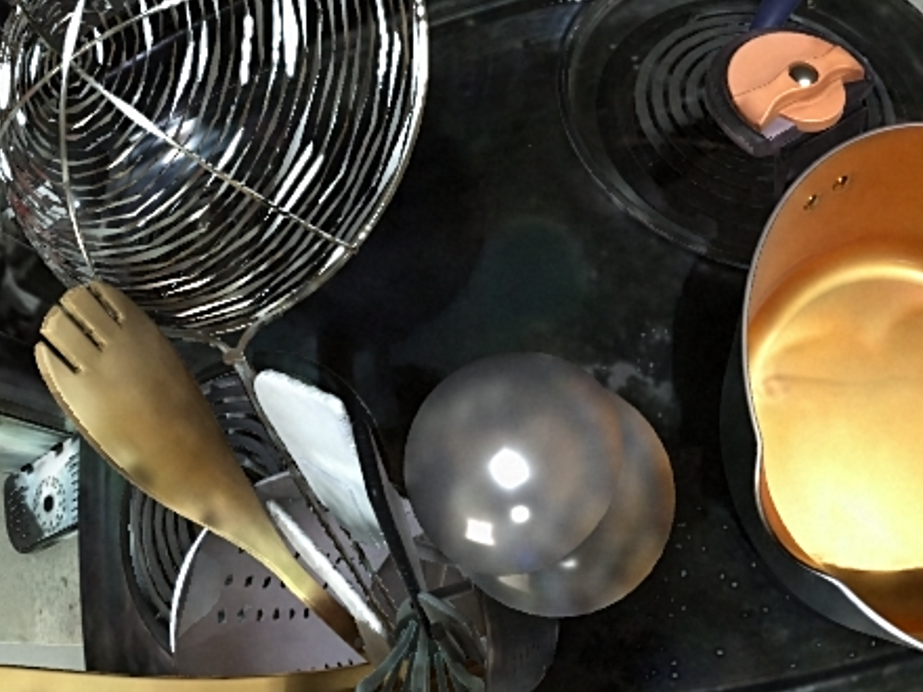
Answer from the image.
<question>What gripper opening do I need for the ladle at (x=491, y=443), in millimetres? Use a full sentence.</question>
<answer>The width of the ladle at (x=491, y=443) is 59 millimetres.</answer>
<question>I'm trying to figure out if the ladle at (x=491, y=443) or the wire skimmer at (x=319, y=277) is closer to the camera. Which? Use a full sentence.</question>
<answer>Comparing how far the ladle at (x=491, y=443) and the wire skimmer at (x=319, y=277) are from the camera, the nearer is the ladle.</answer>
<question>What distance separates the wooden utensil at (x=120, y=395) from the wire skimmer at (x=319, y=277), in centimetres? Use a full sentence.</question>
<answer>The distance separating the wooden utensil at (x=120, y=395) and the wire skimmer at (x=319, y=277) is roughly 6.3 centimetres.</answer>
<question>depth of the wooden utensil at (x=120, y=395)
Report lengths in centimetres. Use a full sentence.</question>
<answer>The depth of the wooden utensil at (x=120, y=395) is 15.8 centimetres.</answer>
